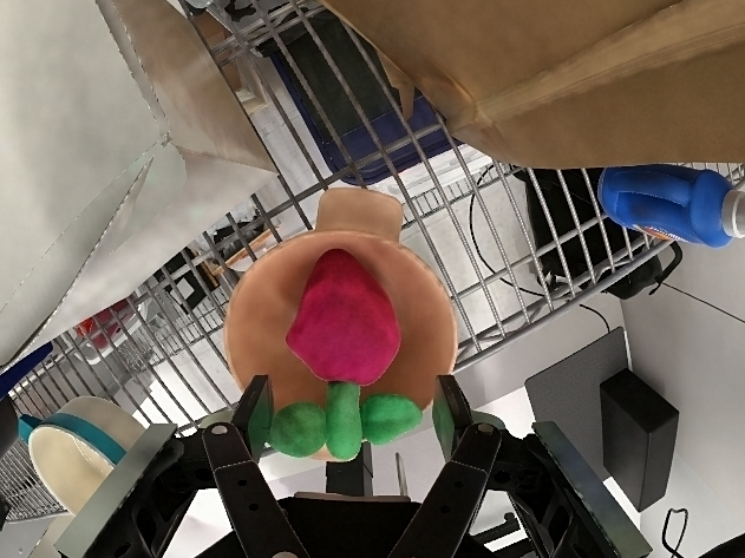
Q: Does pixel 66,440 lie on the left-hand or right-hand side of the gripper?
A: Left, no doubt.
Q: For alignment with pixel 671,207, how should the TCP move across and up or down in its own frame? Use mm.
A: The alignment correction needed for pixel 671,207 in the gripper's frame is 174 mm to the right and 88 mm up.
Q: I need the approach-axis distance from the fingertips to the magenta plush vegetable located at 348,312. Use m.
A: About 0.032 m along the axis.
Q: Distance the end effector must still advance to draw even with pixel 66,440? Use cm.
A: 6.3 cm from the fingertips.
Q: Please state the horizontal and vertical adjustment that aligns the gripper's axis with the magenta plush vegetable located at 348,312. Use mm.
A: You'd move 2 mm to the left and 24 mm up.
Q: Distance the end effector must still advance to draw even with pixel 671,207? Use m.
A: I'd say 0.013 m.
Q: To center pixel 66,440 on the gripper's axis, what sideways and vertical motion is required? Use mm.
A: To center pixel 66,440 on the tool axis, the gripper moves 277 mm to the left and 124 mm down.
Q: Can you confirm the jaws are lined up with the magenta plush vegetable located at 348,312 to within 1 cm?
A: no
